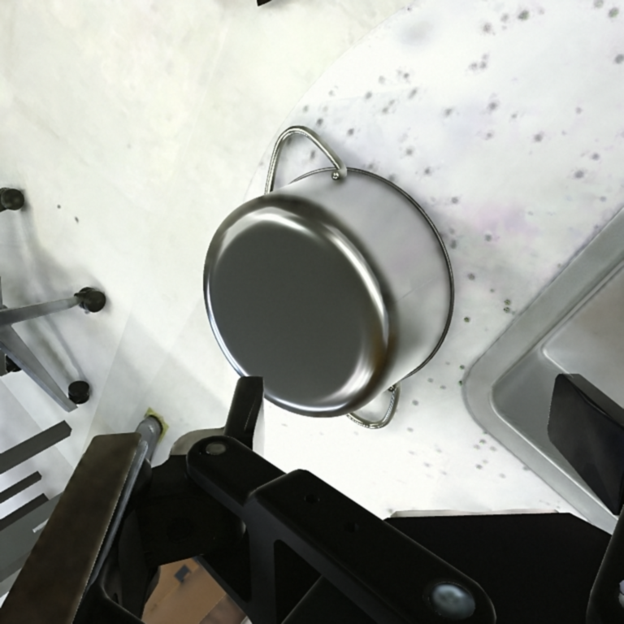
Prompt: Report the point-to-point distance between the silver pot located at (351,315) and the desk chair located at (79,392). Use cm. Digits only.
Response: 160.6

Prompt: depth from camera for pixel (171,149)
Use cm. Digits only.
Response: 114.5

Prompt: Let me know the depth of the silver pot located at (351,315). Use cm. Digits only.
Response: 23.4

Prompt: what depth is the desk chair located at (79,392) at
Use cm. Digits only.
Response: 164.0

Prompt: Let me know the depth of pixel (134,404). Use cm. Digits only.
Response: 157.1

Prompt: What's the range from the camera to pixel (171,126) (cm)? Digits only.
Response: 112.1

